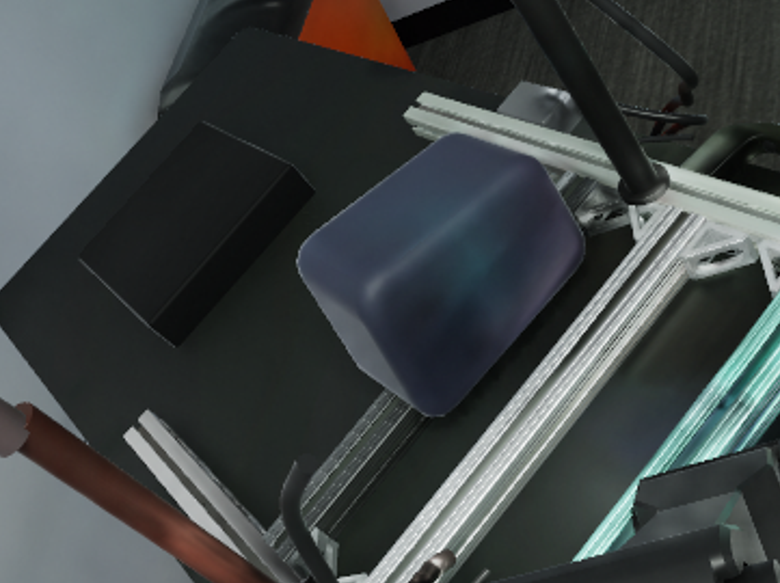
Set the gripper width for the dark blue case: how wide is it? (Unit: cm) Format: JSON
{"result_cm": 21.5}
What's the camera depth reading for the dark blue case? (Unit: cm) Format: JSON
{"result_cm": 72.4}
